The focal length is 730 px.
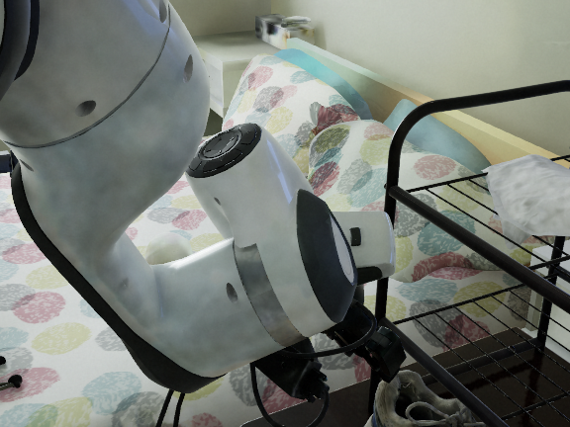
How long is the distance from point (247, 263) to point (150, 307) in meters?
0.075

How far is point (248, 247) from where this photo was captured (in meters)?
0.533

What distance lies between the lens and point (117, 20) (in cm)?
31.2

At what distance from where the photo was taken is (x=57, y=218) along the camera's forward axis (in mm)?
397

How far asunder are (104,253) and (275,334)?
0.153 meters

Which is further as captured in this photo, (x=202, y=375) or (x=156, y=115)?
(x=202, y=375)

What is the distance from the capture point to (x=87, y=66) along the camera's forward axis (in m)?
0.310

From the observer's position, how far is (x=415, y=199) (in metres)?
0.781

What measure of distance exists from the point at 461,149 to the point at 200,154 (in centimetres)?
156.6

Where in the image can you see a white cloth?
(522, 207)

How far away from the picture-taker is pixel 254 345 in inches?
21.07

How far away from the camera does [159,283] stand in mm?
541

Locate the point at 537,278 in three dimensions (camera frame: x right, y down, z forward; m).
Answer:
(0.219, 0.056, 0.638)

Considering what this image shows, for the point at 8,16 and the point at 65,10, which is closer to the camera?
the point at 8,16

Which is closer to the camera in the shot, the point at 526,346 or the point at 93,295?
the point at 93,295

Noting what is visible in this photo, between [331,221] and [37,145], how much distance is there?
0.851 feet

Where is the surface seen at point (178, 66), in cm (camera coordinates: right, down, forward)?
(-5.1, -7.1, 35.0)

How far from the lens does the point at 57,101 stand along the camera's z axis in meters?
0.315
